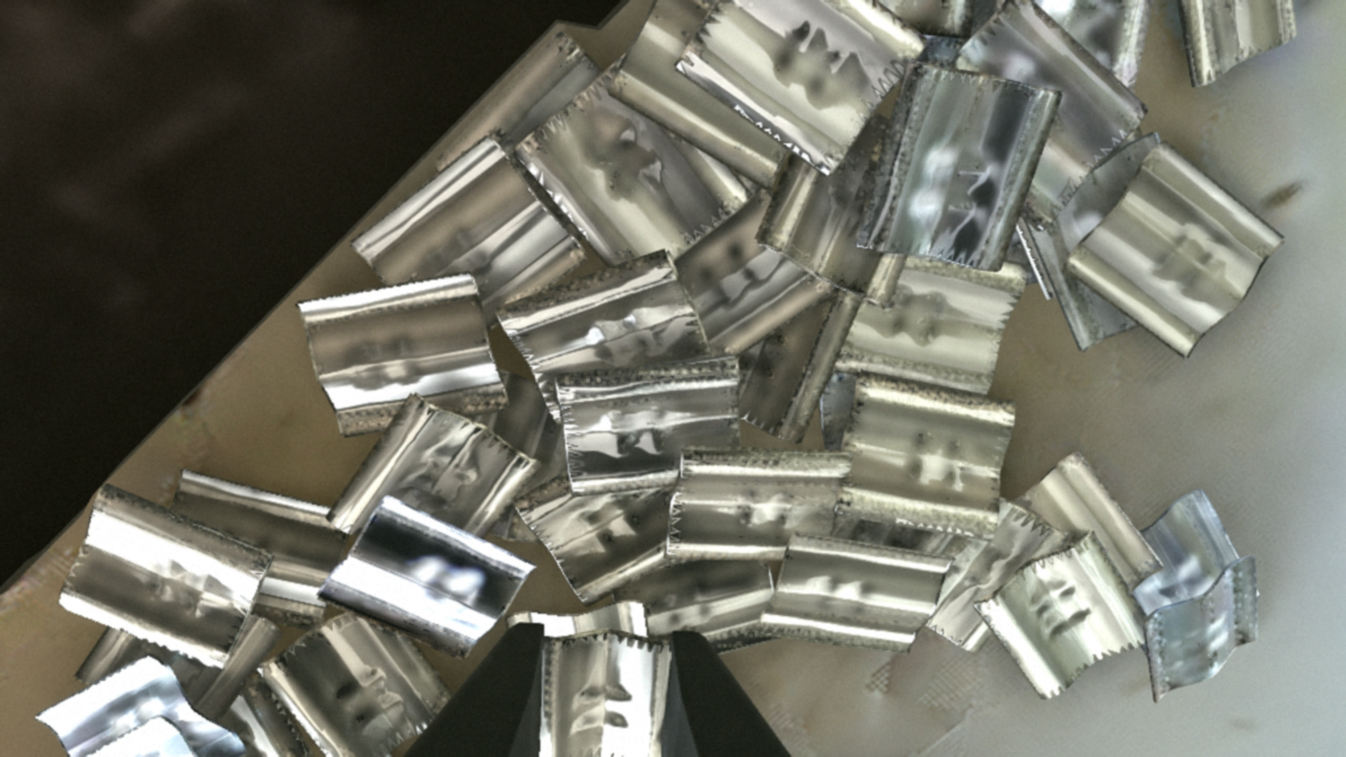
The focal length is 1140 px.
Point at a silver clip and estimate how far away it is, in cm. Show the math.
Position in the image: (1156, 277)
Edge pixels: (1126, 315), (1225, 189)
Apparent span = sqrt((1225 - 1126)^2 + (315 - 189)^2) = 160 px
Real span ≈ 1.5 cm
Distance from the camera = focal length * real span / apparent span = 1140 * 1.5 / 160 = 10.7 cm
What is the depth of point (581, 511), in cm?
12.0
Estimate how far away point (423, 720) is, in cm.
12.7
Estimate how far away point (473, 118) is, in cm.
10.8
